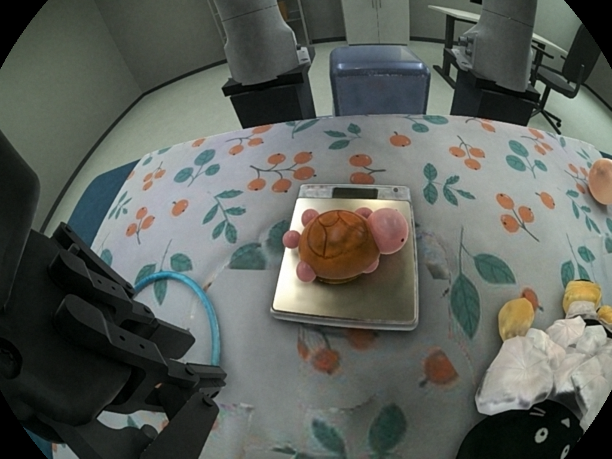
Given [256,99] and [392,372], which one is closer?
[392,372]

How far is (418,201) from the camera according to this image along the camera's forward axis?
0.659ft

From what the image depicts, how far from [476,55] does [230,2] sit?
456 mm

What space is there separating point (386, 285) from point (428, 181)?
124mm

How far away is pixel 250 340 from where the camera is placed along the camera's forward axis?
0.531ft

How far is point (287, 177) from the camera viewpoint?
0.810ft

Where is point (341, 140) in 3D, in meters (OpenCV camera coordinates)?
(0.042, -0.105, 0.265)

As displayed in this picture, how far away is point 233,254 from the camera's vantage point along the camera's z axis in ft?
0.68

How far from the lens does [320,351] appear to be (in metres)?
0.15

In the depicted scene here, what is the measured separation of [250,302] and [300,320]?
0.05m

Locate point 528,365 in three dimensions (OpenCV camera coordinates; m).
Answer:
(0.133, 0.081, 0.080)

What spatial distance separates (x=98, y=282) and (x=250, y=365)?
0.12m

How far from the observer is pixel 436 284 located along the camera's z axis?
158mm

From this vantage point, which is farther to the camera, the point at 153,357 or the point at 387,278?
the point at 387,278

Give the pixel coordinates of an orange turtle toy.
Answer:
(347,237)

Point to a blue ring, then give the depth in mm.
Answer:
(213, 318), 171 mm

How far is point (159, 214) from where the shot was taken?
259 millimetres

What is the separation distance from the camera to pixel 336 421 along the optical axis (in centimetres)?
12.1

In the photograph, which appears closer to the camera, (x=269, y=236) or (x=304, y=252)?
(x=304, y=252)
